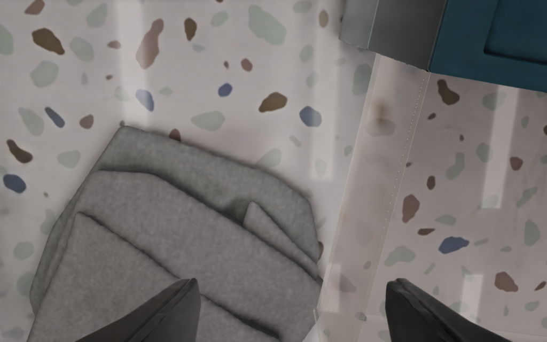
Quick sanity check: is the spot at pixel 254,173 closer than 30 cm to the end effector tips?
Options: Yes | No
Yes
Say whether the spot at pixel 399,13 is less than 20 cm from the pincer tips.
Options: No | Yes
Yes
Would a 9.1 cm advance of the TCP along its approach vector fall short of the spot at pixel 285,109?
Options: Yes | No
Yes
